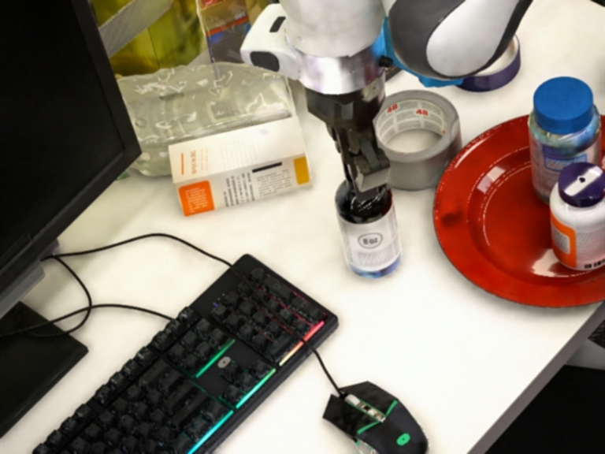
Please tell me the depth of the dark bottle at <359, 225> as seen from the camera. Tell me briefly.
Depth: 173 centimeters.
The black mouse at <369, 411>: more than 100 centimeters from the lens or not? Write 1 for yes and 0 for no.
1
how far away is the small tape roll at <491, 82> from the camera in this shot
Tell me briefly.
Estimated at 193 centimeters.
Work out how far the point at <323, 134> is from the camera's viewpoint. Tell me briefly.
Somewhere near 194 centimeters.
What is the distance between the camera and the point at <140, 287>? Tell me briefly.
184 centimeters from the camera.
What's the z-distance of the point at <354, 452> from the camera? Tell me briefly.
168 centimeters from the camera.
